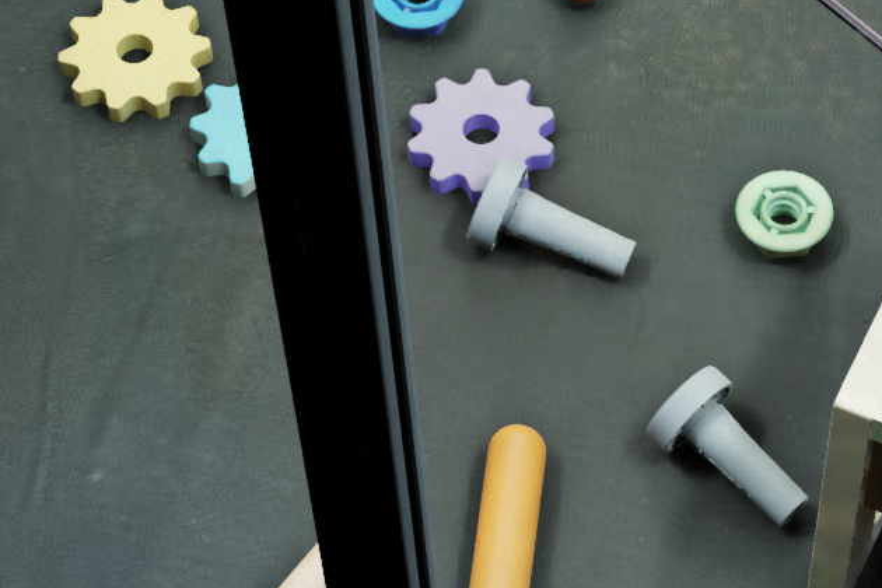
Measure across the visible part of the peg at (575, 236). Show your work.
Physical size ≈ 5.6 cm
Edge pixels: (481, 196), (629, 260)
Size in pixels = √((629 − 481)² + (260 − 196)²) = 161 px
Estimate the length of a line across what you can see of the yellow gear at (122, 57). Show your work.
Physical size ≈ 5.5 cm
Edge pixels: (59, 64), (211, 48)
Size in pixels = √((211 − 59)² + (64 − 48)²) = 153 px
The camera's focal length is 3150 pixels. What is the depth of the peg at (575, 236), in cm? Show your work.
Distance from the camera = focal length × physical size / size in pixels = 3150 × 5.6 / 161 = 109.6 cm
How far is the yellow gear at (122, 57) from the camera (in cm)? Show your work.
Distance from the camera = focal length × physical size / size in pixels = 3150 × 5.5 / 153 = 113.2 cm
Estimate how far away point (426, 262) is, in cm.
111.2
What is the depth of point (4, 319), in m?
1.094
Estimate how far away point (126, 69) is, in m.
1.138
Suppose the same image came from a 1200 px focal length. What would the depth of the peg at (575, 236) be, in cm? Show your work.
Distance from the camera = focal length × physical size / size in pixels = 1200 × 5.6 / 161 = 41.7 cm
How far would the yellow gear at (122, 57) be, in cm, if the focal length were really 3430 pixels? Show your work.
Distance from the camera = focal length × physical size / size in pixels = 3430 × 5.5 / 153 = 123.3 cm
